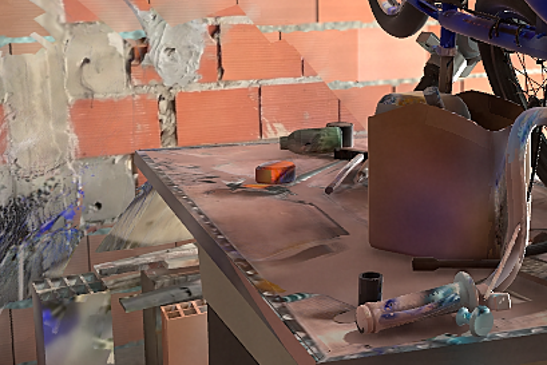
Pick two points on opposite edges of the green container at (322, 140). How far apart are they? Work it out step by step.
Real span ~ 11.2 cm
Edges: (290, 142), (342, 139)
Span in pixels = sqrt((342 - 290)**2 + (142 - 139)**2) = 52 px
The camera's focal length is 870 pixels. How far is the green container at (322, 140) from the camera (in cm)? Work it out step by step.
Depth = focal length * real span / span in pixels = 870 * 11.2 / 52 = 187.4 cm
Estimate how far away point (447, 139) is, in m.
1.105
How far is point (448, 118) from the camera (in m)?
1.098
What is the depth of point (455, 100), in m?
1.184
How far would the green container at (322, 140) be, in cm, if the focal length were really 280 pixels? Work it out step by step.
Depth = focal length * real span / span in pixels = 280 * 11.2 / 52 = 60.3 cm
